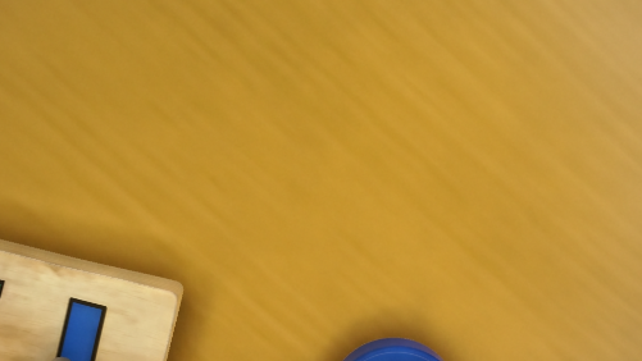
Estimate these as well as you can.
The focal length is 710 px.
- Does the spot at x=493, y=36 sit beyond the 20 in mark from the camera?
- no
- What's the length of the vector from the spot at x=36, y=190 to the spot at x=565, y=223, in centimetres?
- around 14.8 cm
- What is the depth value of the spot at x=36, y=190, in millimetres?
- around 195 mm
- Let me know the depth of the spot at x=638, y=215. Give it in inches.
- around 7.9 in
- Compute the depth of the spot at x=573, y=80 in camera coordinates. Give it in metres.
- around 0.196 m
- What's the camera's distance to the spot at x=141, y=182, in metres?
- around 0.196 m
